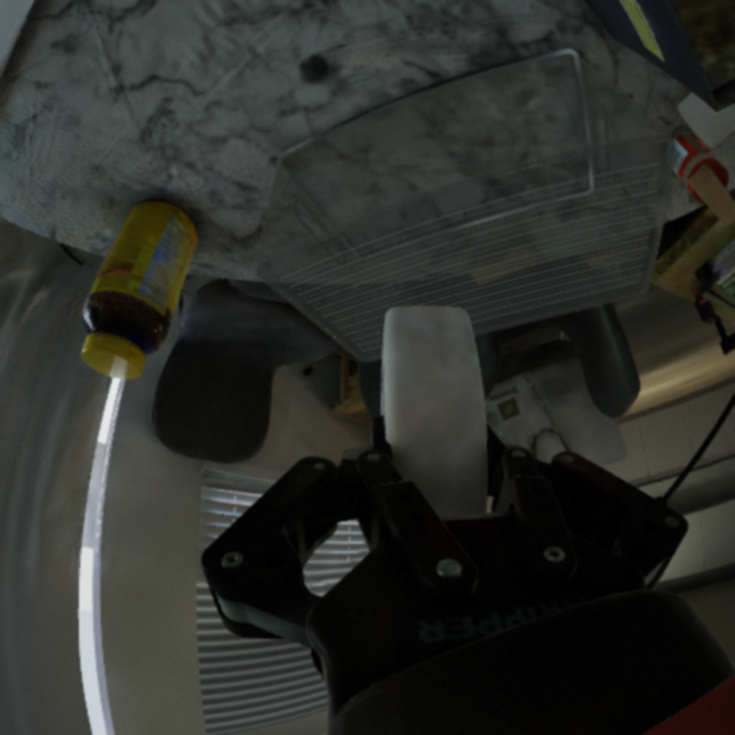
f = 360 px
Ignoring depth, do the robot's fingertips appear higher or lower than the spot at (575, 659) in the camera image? In the camera image, the robot's fingertips appear higher than the spot at (575, 659).
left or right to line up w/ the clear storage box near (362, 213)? Left!
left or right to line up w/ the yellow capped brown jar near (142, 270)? Left!
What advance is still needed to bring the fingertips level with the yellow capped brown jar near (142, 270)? Still 9.9 cm.
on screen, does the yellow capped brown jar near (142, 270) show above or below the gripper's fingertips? In the picture, the yellow capped brown jar near (142, 270) is above the gripper's fingertips.
